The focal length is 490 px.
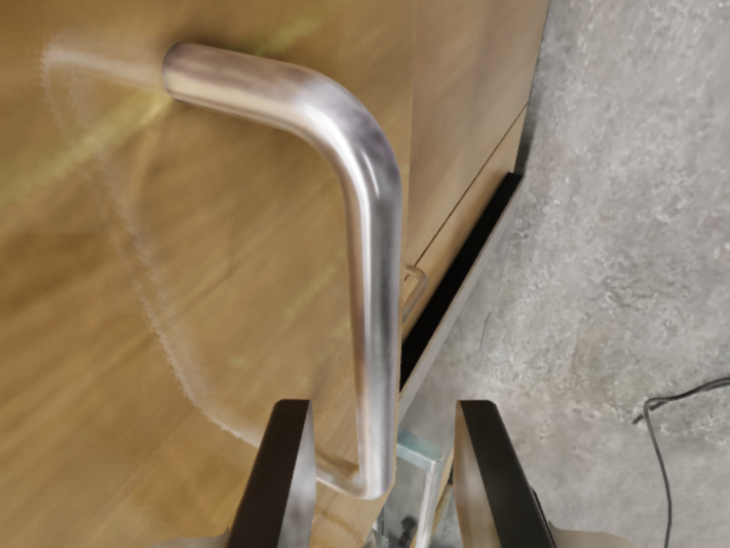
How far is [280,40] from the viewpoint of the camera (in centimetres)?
8.0

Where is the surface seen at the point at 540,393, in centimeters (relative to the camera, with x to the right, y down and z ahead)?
(45.0, 30.4, 124.4)

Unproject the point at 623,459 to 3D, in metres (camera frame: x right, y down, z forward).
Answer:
(0.665, 0.473, 1.245)

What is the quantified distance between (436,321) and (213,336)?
439mm

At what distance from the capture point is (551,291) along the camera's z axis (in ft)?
3.37

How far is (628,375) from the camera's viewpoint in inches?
41.96

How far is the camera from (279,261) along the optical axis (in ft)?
0.33

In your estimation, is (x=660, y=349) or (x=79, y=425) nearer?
(x=79, y=425)

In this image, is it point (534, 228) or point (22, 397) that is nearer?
point (22, 397)

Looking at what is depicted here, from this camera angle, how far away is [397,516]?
0.66m

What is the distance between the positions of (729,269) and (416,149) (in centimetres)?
74.4

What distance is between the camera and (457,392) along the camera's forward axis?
0.81m

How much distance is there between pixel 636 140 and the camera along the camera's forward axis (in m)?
0.76

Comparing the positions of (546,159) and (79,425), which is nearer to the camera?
(79,425)

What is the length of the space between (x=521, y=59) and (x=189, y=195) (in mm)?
591

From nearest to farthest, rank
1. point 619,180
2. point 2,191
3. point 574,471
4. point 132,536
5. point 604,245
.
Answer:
point 2,191
point 132,536
point 619,180
point 604,245
point 574,471

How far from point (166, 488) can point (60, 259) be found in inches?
2.13

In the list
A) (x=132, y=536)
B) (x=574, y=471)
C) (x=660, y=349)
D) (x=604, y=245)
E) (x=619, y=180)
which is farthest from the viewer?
(x=574, y=471)

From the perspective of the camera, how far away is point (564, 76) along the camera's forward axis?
0.75 m

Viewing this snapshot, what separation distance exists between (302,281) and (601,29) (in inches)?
30.10

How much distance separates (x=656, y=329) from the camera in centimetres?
95.7

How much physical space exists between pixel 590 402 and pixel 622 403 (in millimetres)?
72

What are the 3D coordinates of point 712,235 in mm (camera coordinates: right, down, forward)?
(575, -63, 793)
